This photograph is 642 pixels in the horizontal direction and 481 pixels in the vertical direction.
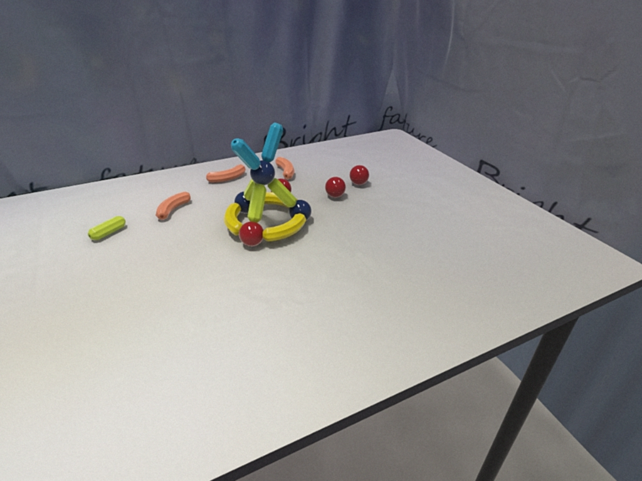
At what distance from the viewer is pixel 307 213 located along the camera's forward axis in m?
0.626

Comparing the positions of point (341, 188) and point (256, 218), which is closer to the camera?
point (256, 218)

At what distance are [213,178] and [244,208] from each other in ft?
0.437

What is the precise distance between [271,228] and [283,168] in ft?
0.753

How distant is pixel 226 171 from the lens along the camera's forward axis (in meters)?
0.747

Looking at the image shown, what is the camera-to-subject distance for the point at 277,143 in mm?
576

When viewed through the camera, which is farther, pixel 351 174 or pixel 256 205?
pixel 351 174

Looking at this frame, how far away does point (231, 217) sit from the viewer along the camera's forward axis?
60.2 centimetres

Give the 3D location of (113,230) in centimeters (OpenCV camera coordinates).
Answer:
(-30.5, -1.4, 61.1)

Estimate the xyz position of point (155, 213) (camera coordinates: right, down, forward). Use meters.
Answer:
(-0.254, -0.041, 0.639)

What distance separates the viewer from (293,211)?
623 millimetres

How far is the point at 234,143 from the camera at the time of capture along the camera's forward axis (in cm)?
53.1

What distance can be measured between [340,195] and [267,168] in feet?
0.543

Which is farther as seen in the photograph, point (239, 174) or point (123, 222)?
point (239, 174)

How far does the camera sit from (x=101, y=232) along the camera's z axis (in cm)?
59.4

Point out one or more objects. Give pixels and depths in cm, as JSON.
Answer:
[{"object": "lime green cylinder", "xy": [104, 231], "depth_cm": 59.7}, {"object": "orange curved cylinder", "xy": [217, 178], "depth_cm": 74.0}]

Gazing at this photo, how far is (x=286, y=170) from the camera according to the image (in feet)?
2.466

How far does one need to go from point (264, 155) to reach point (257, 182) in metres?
0.039
